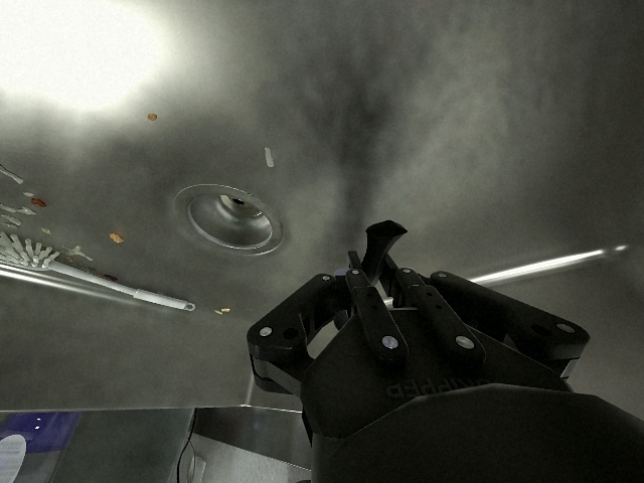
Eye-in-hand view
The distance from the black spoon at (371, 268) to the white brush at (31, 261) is 15.7 in.
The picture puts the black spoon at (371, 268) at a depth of 5.6 in.
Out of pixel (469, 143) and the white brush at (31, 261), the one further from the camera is the white brush at (31, 261).
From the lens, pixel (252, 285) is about 13.0 in away.
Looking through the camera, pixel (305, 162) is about 6.0 in away.
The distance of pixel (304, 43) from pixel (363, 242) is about 6.8 in.
